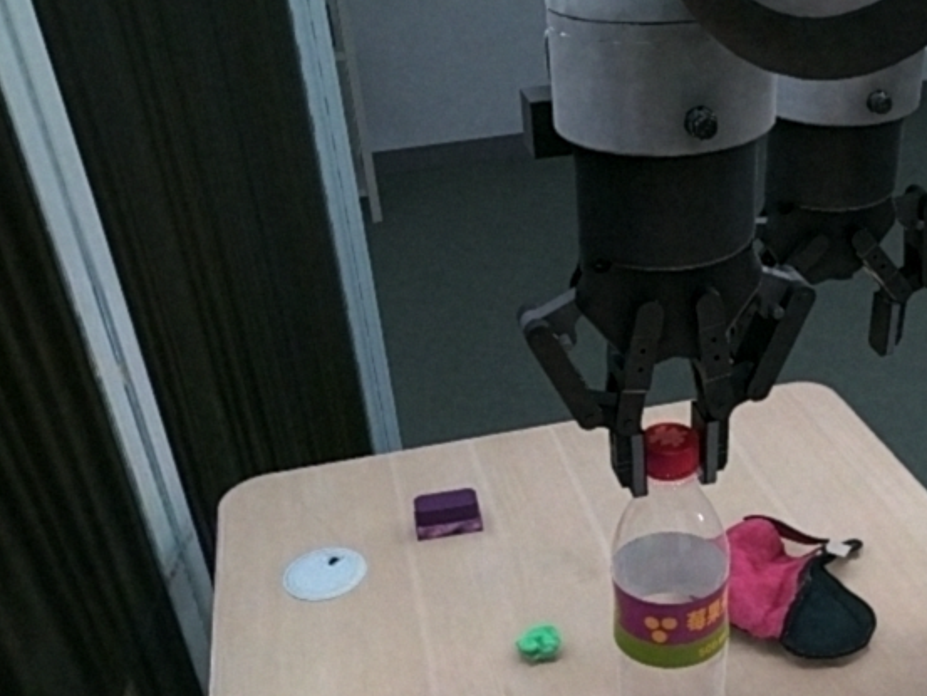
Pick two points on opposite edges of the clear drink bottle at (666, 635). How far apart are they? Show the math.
Real size ≈ 6.1 cm
Endpoints: (613, 635), (729, 635)
Size in the image = 729 - 613 = 116 px
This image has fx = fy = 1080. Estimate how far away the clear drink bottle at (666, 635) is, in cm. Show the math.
Distance from the camera = focal length · real size / size in the image = 1080 · 6.1 / 116 = 56.8 cm
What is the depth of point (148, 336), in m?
1.098
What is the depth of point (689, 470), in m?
0.515
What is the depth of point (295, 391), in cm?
141.7
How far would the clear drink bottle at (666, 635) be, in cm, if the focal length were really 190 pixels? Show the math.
Distance from the camera = focal length · real size / size in the image = 190 · 6.1 / 116 = 10.0 cm
